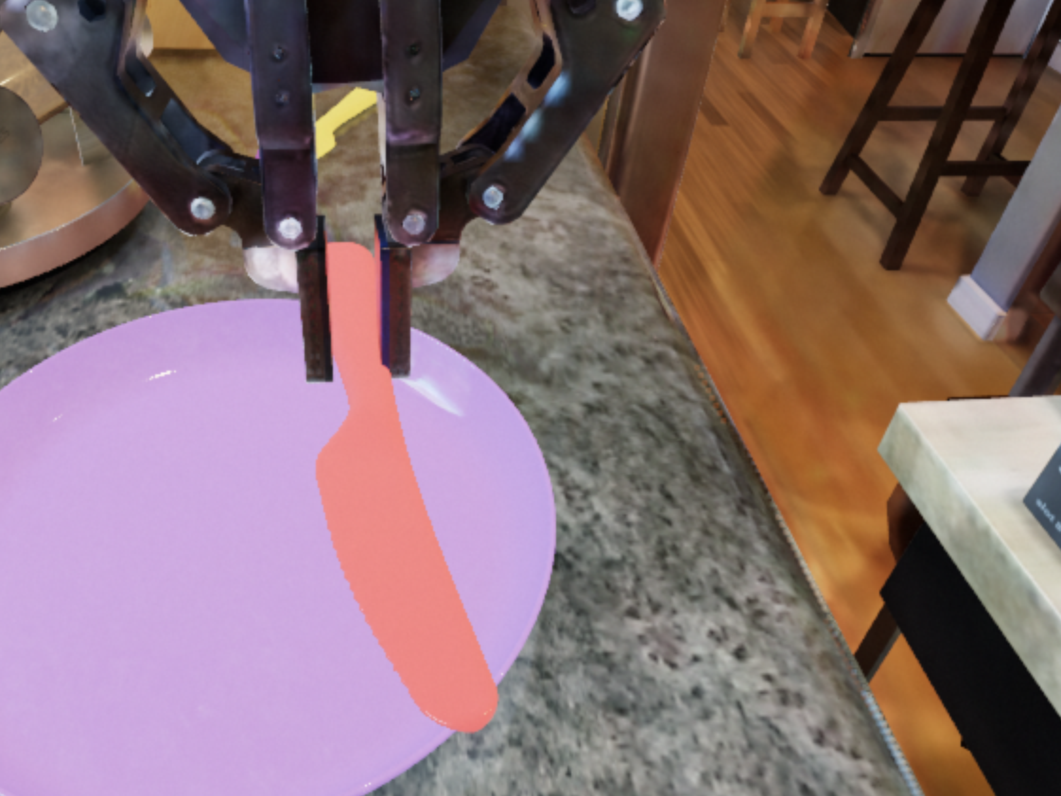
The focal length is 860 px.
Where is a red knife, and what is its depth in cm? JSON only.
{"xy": [420, 624], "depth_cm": 14.9}
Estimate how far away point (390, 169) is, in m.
0.19
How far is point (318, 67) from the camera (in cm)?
17.7
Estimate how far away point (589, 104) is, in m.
0.18
